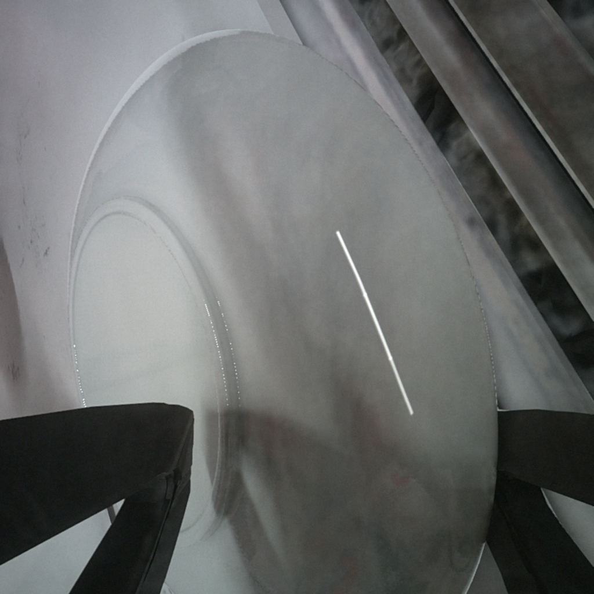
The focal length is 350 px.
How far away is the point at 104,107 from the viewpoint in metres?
0.184

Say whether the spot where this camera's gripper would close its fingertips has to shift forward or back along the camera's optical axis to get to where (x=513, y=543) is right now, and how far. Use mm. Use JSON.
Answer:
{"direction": "back", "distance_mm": 17}

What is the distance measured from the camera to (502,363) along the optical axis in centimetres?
8.9

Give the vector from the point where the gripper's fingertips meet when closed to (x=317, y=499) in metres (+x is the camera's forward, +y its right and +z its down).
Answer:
(-0.006, -0.002, 0.007)

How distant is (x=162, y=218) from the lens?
0.259 ft

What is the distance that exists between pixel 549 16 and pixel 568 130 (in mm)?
20

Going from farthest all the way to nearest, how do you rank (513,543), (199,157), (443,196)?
(443,196) > (199,157) > (513,543)

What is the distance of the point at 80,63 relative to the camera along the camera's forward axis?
199 mm

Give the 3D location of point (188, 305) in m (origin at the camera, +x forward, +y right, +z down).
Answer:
(0.076, -0.023, 0.002)

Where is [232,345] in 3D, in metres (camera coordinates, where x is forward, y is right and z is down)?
(0.070, -0.013, 0.009)

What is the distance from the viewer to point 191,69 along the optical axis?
3.22 inches

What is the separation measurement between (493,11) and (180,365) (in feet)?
0.311

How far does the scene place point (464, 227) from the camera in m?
0.092

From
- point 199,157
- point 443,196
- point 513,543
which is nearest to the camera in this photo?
point 513,543

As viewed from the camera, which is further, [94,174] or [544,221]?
[94,174]

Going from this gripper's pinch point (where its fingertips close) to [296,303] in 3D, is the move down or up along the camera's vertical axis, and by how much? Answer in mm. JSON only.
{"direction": "up", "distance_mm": 27}

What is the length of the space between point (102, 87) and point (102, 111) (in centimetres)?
1.1

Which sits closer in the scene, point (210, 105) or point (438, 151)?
point (210, 105)

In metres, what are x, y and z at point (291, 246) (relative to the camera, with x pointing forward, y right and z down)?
(0.061, -0.001, -0.009)

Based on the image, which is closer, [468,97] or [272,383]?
[272,383]

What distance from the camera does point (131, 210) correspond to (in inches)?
3.40

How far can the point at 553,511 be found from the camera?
8.3 cm

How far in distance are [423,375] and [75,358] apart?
0.126 m

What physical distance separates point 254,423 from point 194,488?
0.097 ft

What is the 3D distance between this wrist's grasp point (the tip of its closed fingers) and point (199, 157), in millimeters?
63

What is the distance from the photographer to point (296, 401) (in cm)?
6.2

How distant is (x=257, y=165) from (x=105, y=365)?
8.4 centimetres
